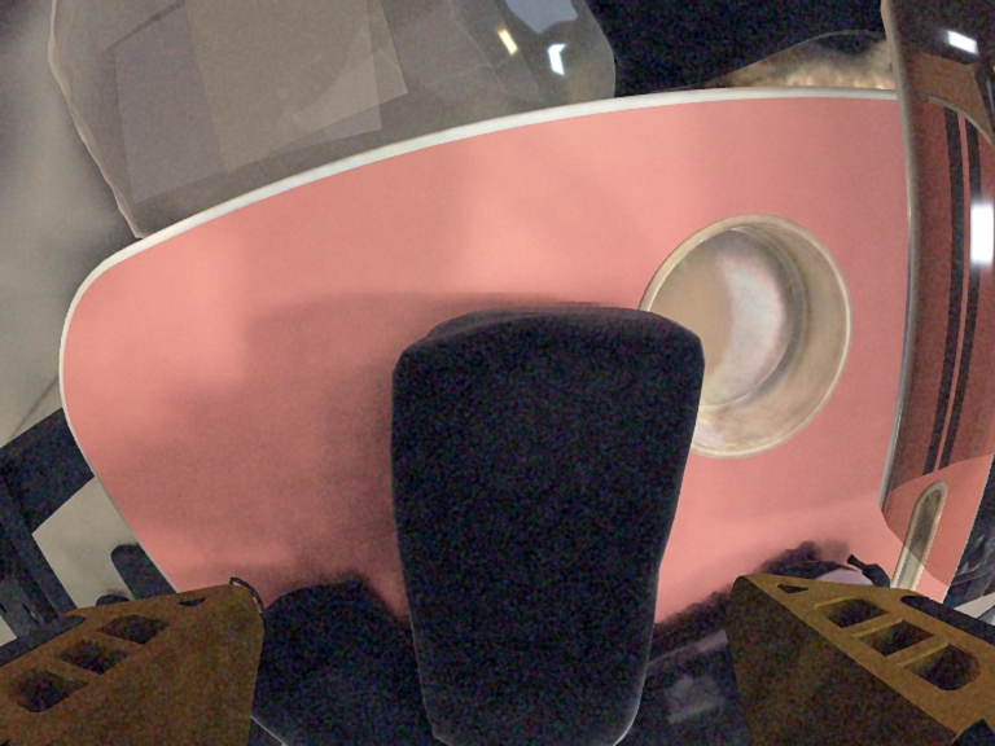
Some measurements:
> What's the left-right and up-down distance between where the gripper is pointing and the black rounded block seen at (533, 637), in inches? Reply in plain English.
The in-plane displacement between the gripper axis and the black rounded block seen at (533, 637) amounts to 0.4 in to the right and 0.7 in down.
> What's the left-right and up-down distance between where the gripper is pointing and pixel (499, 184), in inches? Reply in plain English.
The in-plane displacement between the gripper axis and pixel (499, 184) amounts to 0.1 in to the right and 3.0 in up.
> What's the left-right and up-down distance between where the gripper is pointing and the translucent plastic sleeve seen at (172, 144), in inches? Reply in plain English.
The in-plane displacement between the gripper axis and the translucent plastic sleeve seen at (172, 144) amounts to 8.6 in to the left and 5.1 in up.
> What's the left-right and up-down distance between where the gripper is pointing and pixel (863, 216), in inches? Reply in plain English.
The in-plane displacement between the gripper axis and pixel (863, 216) amounts to 4.5 in to the right and 3.0 in up.
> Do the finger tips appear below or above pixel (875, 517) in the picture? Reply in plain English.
In the picture, the finger tips are below pixel (875, 517).
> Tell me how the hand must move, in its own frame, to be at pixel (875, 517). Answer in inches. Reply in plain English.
The hand-frame displacement from the fingertips to pixel (875, 517) is 6.2 in to the right, 1.5 in down and 2.4 in forward.
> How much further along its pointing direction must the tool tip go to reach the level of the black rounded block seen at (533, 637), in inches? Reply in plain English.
Projected onto the approach axis, the distance from the fingertips to the black rounded block seen at (533, 637) comes to 0.3 in.
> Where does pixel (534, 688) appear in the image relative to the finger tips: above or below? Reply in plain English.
Pixel (534, 688) appears below the finger tips in the image.
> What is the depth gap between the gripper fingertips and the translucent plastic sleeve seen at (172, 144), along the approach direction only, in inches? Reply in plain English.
In the pointing direction, the distance still to close between the jaws and the translucent plastic sleeve seen at (172, 144) is 9.7 in.
